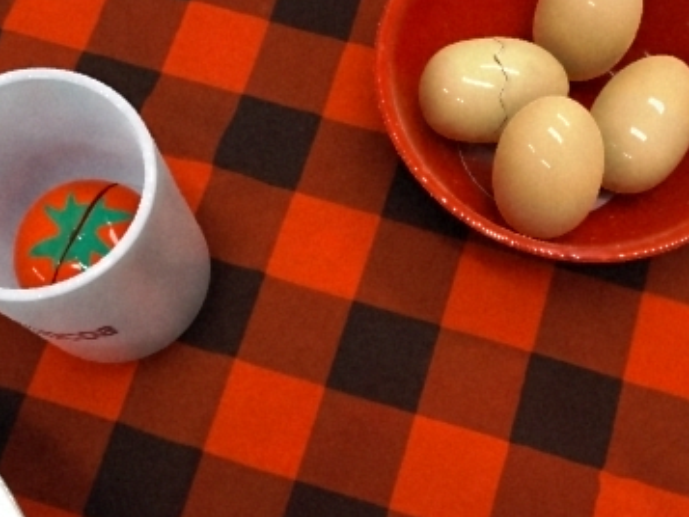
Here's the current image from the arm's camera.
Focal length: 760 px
Prompt: How long would a straight line from pixel <159, 309> to the egg seen at <551, 190> be?
Response: 159 mm

Prompt: Give me the depth of the egg seen at <551, 190>.
Response: 299 mm

Prompt: What's the depth to pixel <493, 269>?
Response: 339 mm

Prompt: Depth estimate for pixel <415, 182>, please.
Response: 353 mm

